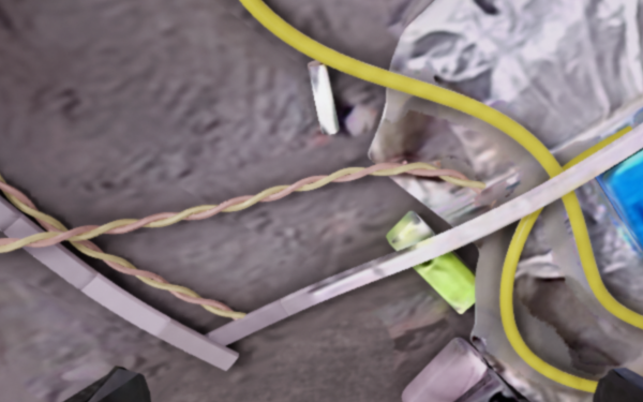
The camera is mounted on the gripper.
Camera-to-yellow cable at (510,266) range? Reply in plain English.
Answer: The yellow cable at (510,266) has a depth from the camera of 16.0 inches.
Order the long flat white strip at (579,174) and the small pale pink block at (446,384) by distance to the camera: which is closest? Reply in plain English.
Answer: Of the two, the long flat white strip at (579,174) and the small pale pink block at (446,384), the one nearest the camera is the long flat white strip.
What's the 3D distance the twisted wires at (465,181) to the small pale pink block at (446,384)? Reply in plain English.
Answer: A straight line from the twisted wires at (465,181) to the small pale pink block at (446,384) would be 5.3 inches long.
Say the depth of the surface at (184,300). Reply in plain English.
Answer: The camera is separated from the surface at (184,300) by 15.8 inches.
Not the pixel distance, the real one: how far is the surface at (453,87) from the yellow cable at (510,266)? Reply in plain English.
Answer: The yellow cable at (510,266) lies at a distance from the surface at (453,87) of about 4.0 inches.
How far does the camera sit from the twisted wires at (465,181)? Reply in plain English.
Answer: The range from the camera to the twisted wires at (465,181) is 15.3 inches.
